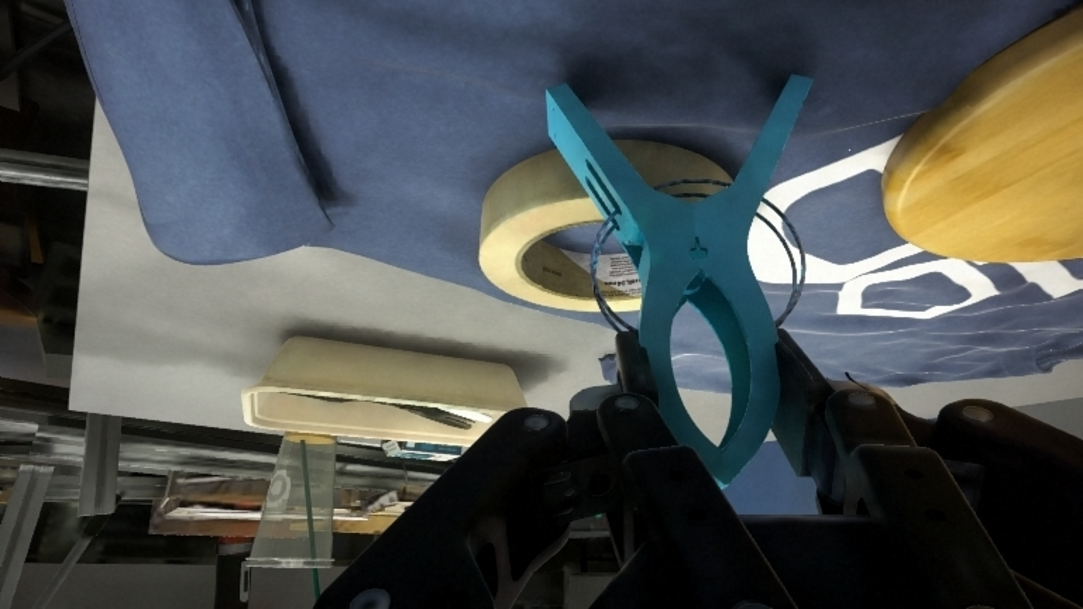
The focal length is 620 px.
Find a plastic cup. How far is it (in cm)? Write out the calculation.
Pixel: (306, 454)
Endpoints: (268, 494), (333, 497)
Size in pixels = sqrt((333 - 268)^2 + (497 - 494)^2) = 65 px
Actual size ≈ 7.7 cm
Depth = focal length * actual size / size in pixels = 620 * 7.7 / 65 = 73.4 cm
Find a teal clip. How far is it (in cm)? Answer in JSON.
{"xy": [686, 253], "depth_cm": 16.3}
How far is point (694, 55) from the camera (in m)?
0.19
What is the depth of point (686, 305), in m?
0.37
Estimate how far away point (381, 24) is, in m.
0.18
